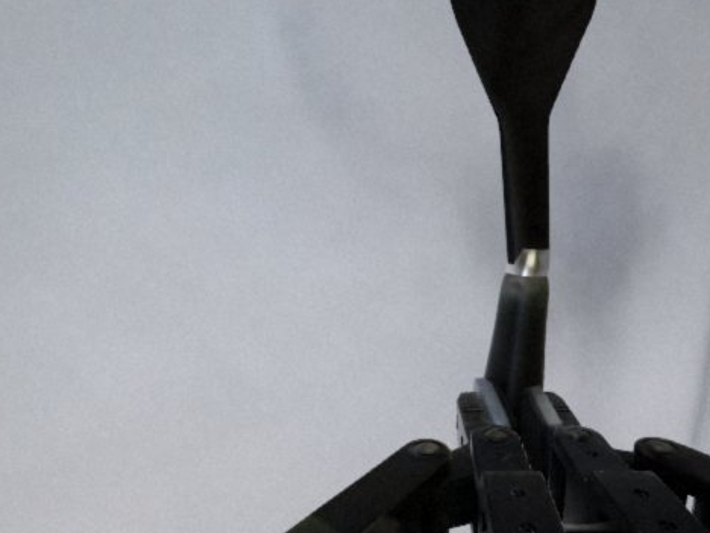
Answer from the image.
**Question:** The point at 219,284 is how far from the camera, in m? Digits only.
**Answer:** 0.241

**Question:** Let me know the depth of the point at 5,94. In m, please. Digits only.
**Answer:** 0.227

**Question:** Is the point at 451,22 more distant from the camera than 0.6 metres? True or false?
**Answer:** False

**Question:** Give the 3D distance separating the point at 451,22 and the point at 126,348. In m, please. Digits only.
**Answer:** 0.239

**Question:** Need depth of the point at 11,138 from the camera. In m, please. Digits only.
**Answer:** 0.226

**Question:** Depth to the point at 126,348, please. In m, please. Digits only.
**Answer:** 0.230

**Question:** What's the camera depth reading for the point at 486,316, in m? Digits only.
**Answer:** 0.275

